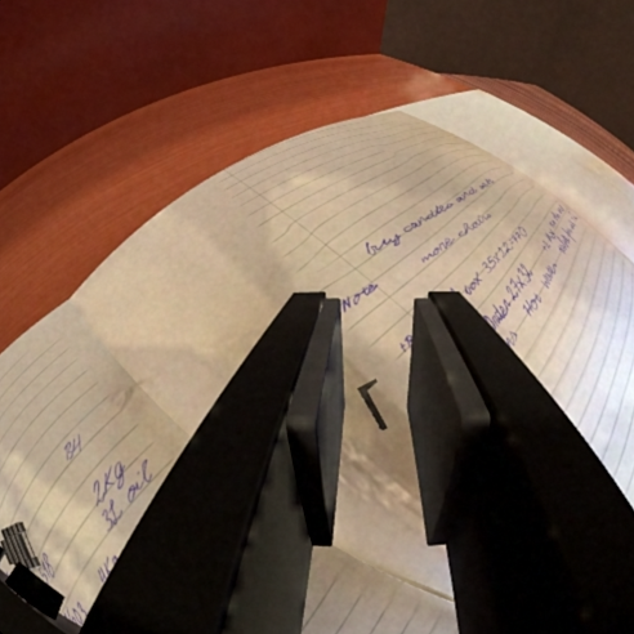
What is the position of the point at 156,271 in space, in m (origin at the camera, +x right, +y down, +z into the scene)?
(-0.055, -0.015, 0.101)

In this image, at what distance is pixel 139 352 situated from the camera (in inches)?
3.50

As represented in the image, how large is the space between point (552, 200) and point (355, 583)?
0.190 m

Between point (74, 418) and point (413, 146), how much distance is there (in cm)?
18.1

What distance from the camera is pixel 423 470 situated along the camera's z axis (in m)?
0.046

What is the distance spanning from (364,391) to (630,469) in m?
0.089

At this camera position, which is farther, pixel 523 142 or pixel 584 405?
pixel 523 142

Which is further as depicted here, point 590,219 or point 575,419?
point 590,219

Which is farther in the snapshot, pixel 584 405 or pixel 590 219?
pixel 590 219

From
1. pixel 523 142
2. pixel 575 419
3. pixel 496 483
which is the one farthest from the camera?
pixel 523 142

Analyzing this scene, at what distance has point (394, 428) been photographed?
73 millimetres

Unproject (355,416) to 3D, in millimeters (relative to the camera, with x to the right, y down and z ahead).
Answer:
(9, 24, 75)

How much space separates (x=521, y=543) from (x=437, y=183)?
0.440ft

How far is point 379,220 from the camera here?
10.6cm

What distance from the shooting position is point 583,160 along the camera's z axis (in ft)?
0.612

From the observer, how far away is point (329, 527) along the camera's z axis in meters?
0.038

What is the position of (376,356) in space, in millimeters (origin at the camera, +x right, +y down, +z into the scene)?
(15, 10, 81)

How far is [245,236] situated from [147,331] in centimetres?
4.4

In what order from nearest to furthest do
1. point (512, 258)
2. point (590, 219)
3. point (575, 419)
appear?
point (575, 419)
point (512, 258)
point (590, 219)

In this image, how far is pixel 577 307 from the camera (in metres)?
0.089

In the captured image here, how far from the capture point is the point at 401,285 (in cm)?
9.2

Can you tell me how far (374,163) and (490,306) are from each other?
3.18 inches

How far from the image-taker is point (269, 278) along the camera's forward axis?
3.70 inches
